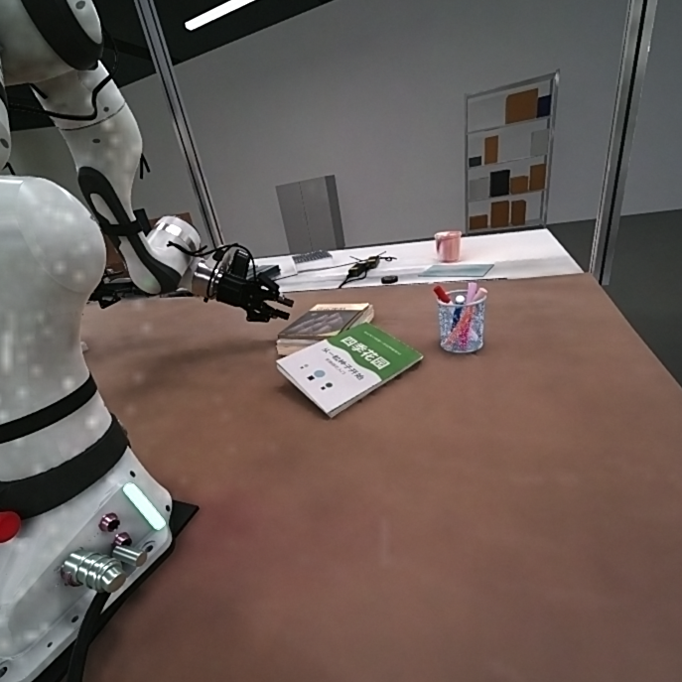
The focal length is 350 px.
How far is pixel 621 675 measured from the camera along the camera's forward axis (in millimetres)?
246

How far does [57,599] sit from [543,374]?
0.692 m

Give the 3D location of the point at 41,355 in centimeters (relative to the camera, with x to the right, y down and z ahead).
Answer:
(-26.2, 1.3, 29.7)

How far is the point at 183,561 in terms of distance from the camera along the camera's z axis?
0.376 metres

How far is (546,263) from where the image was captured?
1158mm

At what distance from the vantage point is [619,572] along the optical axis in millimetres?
306

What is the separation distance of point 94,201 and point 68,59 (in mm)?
217

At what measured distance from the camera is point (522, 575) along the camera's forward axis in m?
0.315

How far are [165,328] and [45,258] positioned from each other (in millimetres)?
1018

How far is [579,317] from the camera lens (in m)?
0.767

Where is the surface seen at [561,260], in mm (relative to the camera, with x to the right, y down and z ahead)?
(711, -259, 1161)

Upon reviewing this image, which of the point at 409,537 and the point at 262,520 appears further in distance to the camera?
the point at 262,520

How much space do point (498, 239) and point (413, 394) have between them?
127.0cm

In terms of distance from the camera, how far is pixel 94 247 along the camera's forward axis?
0.294 metres

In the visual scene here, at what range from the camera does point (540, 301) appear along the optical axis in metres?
0.879

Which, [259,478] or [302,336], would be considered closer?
[259,478]

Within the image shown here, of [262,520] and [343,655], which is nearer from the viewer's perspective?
[343,655]
